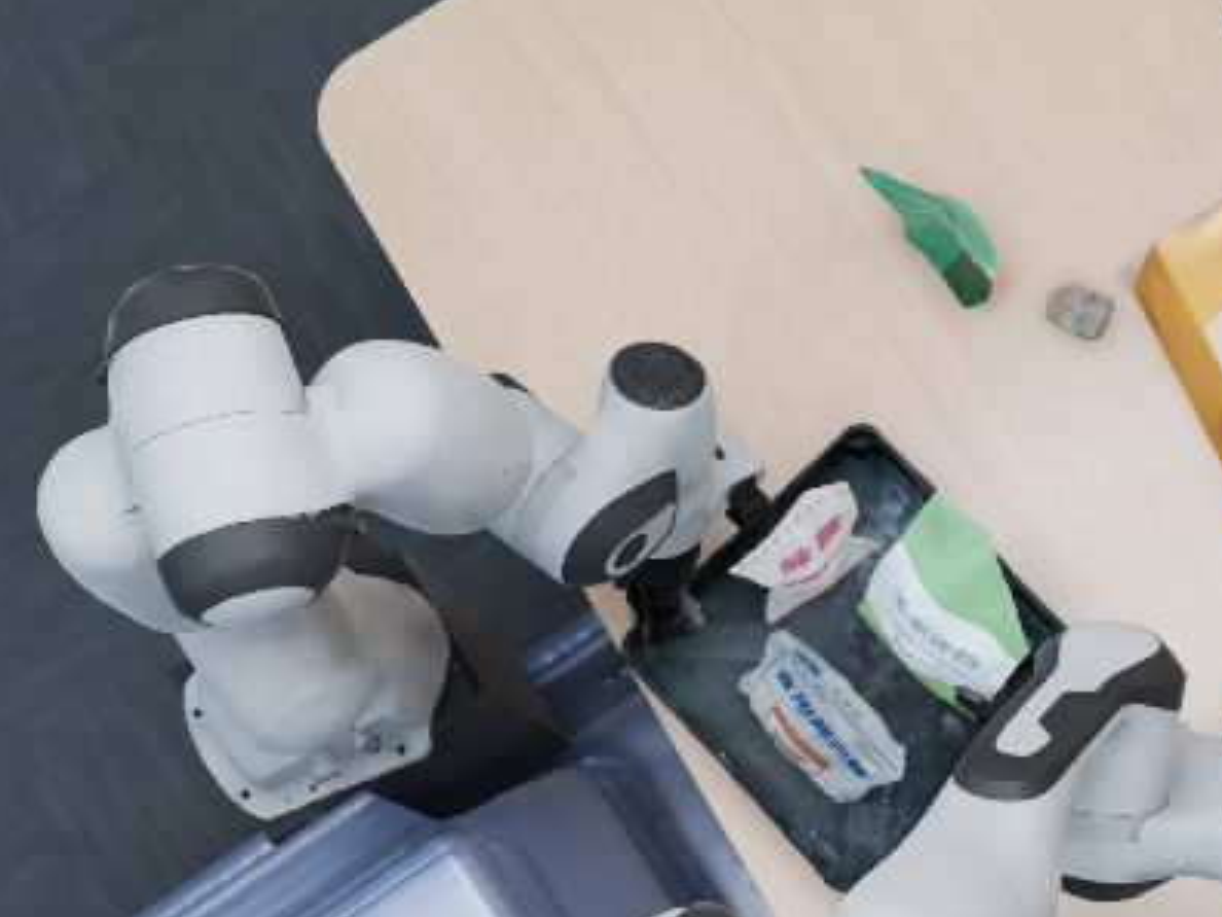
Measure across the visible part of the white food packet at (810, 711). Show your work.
True size ≈ 13.7 cm
Opposite edges: (762, 663), (882, 783)
Size in pixels = √((882 − 762)² + (783 − 663)²) = 170 px
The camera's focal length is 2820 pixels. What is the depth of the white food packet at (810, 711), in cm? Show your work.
Distance from the camera = focal length × true size ÷ size in pixels = 2820 × 13.7 ÷ 170 = 227.3 cm
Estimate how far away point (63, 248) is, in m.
3.191
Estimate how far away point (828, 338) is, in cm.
231.8
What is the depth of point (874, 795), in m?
2.239
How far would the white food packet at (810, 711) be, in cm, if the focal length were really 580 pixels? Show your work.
Distance from the camera = focal length × true size ÷ size in pixels = 580 × 13.7 ÷ 170 = 46.7 cm
